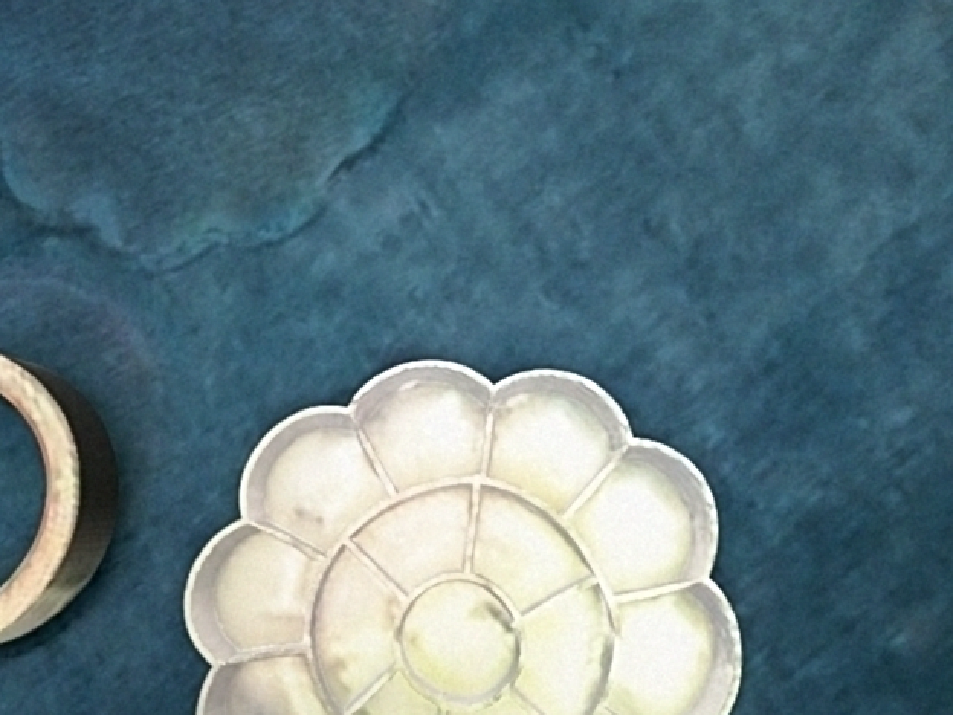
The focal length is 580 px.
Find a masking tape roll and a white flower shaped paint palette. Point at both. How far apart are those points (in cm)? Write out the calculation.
Masking tape roll: pixel (83, 483), depth ~ 17.9 cm
White flower shaped paint palette: pixel (428, 547), depth ~ 19.3 cm
Difference across the image ~ 10.7 cm
Depth difference = 19.3 - 17.9 = 1.4 cm
Straight-line distance = sqrt(difference across the image**2 + depth difference**2) = sqrt(10.7**2 + 1.4**2) = 10.8 cm
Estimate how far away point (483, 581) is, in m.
0.187
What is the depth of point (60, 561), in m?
0.175
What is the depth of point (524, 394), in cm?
19.8
